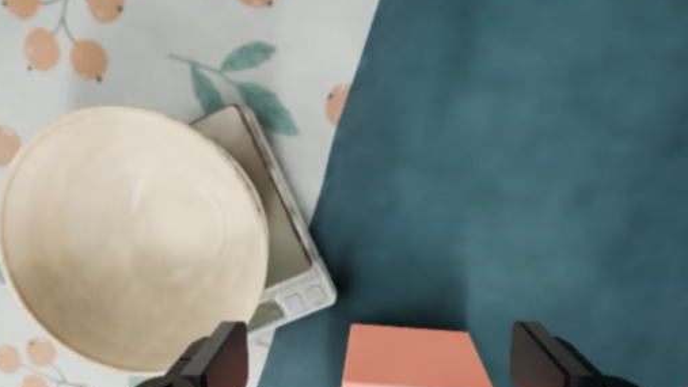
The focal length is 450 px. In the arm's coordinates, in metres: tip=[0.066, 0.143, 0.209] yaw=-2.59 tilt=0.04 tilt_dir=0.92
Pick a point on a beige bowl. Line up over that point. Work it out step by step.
Beige bowl: pixel (79, 249)
Spot straight below the gripper: (379, 252)
Offset right in the image ≈ -0.152 m
Offset up in the image ≈ 0.011 m
Image right, in the arm's axes = (cos(yaw), sin(yaw)) = (cos(-2.59), sin(-2.59)) = (-0.852, -0.524)
Image up, in the arm's axes = (-sin(yaw), cos(yaw)) = (0.524, -0.852)
Move = offset right × image right + offset up × image up = -0.152 × (-0.852, -0.524) + 0.011 × (0.524, -0.852) = (0.135, 0.070) m
New position = tip + move = (0.066, 0.143) + (0.135, 0.070) = (0.201, 0.213) m
Distance to move = √(0.135² + 0.070²) = 0.152 m
Lined up already (within 0.02 m)? 0.152 ≥ 0.02, so no
